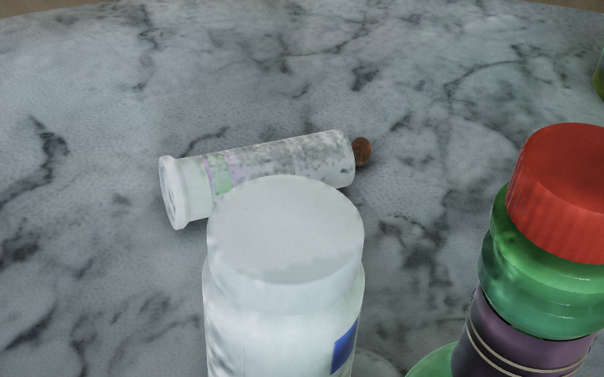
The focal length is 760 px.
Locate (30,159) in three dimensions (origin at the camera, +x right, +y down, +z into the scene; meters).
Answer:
(-0.137, -0.015, 0.386)

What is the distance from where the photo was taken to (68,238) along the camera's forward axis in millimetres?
347

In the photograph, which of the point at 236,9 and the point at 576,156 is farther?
the point at 236,9

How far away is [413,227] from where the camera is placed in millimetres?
363

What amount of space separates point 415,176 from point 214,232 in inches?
7.43

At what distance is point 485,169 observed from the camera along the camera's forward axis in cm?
39.6

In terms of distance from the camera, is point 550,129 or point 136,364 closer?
point 550,129

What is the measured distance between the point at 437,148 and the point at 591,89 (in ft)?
0.38

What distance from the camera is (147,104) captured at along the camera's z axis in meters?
0.42

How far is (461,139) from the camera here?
1.357 ft

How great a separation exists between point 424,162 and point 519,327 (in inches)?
10.38

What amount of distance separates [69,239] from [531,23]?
0.33 meters

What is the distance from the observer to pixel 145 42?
1.541ft

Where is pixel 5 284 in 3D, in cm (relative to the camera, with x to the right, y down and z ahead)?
(-12.6, 4.1, 32.6)

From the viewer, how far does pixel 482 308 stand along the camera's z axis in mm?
146

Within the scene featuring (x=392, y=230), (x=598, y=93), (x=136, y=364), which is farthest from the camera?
(x=598, y=93)

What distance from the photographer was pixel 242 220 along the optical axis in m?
0.23

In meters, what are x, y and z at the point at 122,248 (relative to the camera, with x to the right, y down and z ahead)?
(-0.081, 0.027, 0.344)

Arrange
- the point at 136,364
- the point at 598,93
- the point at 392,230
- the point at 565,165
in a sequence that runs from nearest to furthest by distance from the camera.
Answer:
the point at 565,165
the point at 136,364
the point at 392,230
the point at 598,93

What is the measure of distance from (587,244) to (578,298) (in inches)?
0.51

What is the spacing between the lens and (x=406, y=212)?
1.213ft

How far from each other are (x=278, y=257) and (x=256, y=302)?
0.046 feet

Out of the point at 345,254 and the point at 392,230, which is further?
the point at 392,230
